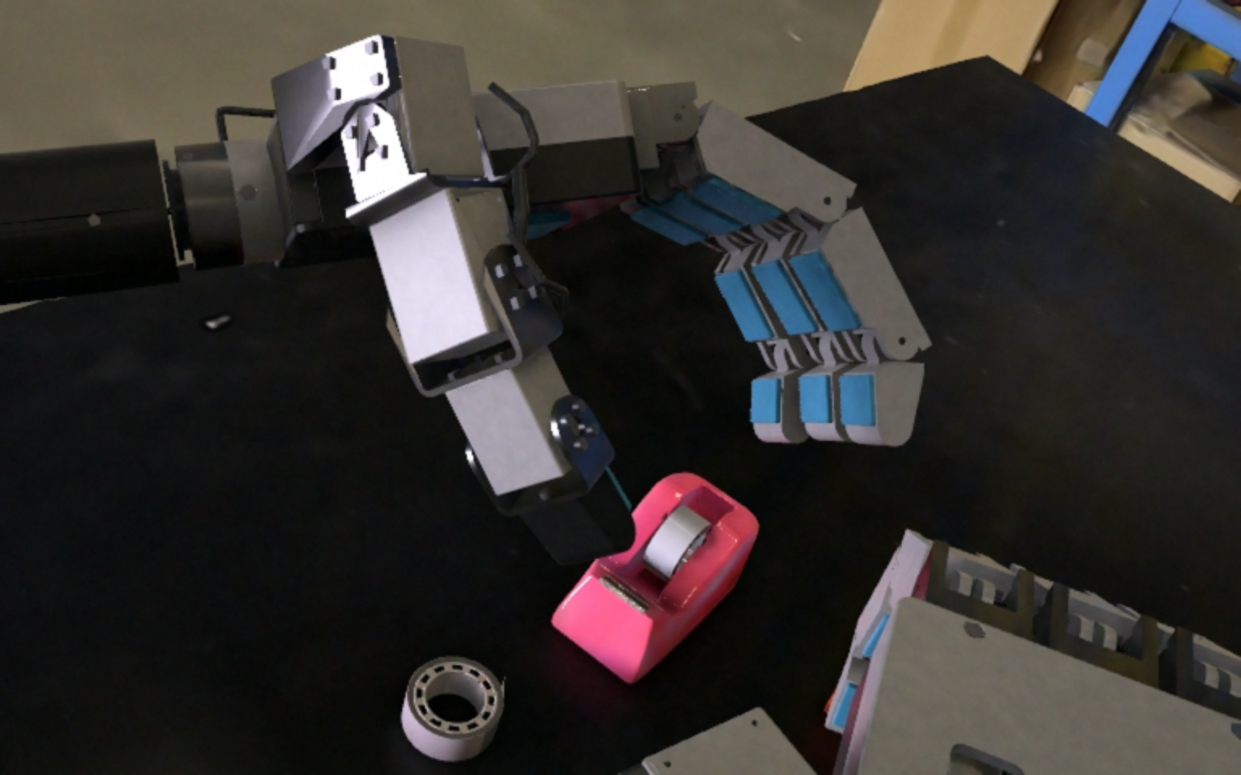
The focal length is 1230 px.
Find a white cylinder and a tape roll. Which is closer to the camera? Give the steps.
White cylinder: at (681, 522), depth ≈ 57.7 cm
Tape roll: at (424, 688), depth ≈ 51.2 cm
Depths: 51.2 < 57.7
Answer: tape roll
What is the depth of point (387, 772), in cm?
49.8
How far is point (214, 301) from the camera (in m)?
0.684
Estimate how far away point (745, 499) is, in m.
0.671
